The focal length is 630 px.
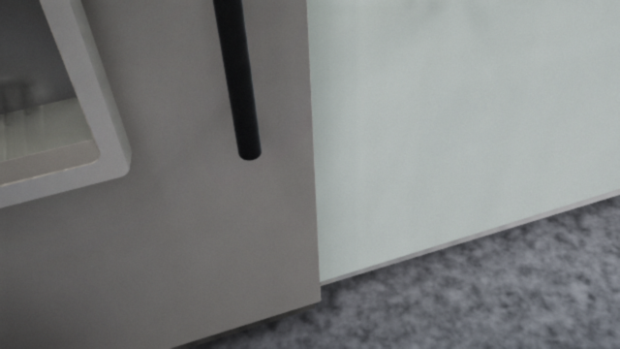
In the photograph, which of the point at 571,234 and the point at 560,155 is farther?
the point at 571,234

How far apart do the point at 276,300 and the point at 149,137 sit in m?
0.20

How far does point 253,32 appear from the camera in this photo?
1.029 feet

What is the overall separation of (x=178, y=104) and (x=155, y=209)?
7.8 centimetres

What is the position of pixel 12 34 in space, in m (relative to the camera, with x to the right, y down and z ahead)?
(-0.143, -0.067, 0.303)

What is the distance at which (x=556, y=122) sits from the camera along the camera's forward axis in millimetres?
478

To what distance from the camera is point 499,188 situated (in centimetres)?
51.3

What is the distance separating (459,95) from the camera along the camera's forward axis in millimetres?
422

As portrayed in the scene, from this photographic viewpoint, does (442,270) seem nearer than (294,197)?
No

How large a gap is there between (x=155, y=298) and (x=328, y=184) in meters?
0.14

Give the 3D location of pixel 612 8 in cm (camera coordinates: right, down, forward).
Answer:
(19.9, -10.9, 41.4)

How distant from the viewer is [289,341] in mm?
516

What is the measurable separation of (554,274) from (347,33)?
0.32 m

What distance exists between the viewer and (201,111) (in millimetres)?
337

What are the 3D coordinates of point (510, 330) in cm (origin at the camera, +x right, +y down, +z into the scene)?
(16.4, 12.8, 51.6)

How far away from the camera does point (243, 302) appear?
0.47 meters

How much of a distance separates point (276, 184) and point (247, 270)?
3.31 inches

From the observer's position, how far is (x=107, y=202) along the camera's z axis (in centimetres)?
35.9

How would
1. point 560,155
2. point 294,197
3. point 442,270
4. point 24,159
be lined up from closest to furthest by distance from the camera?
point 24,159, point 294,197, point 560,155, point 442,270

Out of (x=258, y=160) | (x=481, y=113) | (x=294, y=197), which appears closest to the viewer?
(x=258, y=160)

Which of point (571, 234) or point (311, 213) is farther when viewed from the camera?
point (571, 234)

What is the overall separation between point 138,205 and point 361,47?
0.16m

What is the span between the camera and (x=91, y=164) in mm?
322
